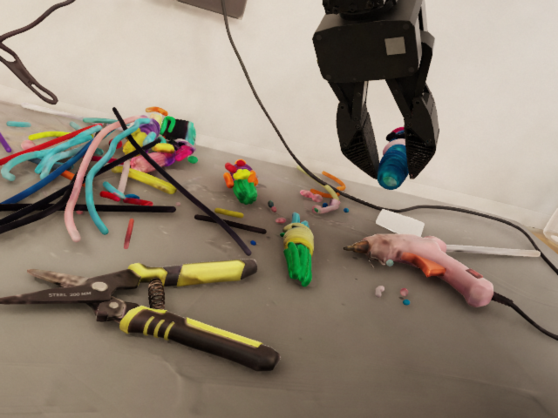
- How far are the white glue stick located at (527, 252) and the long black pipe cleaner located at (235, 239) from each other (cm)? Roughly is fine.
- 39cm
- How far are the dark grey power cord located at (257, 98) and the spot at pixel (174, 131) from each other (cm)? Roughly is fine.
- 13cm
- How far are the pink pipe cleaner located at (69, 210) and the spot at pixel (151, 373) from each other (cm)? Roughly is fine.
- 18cm
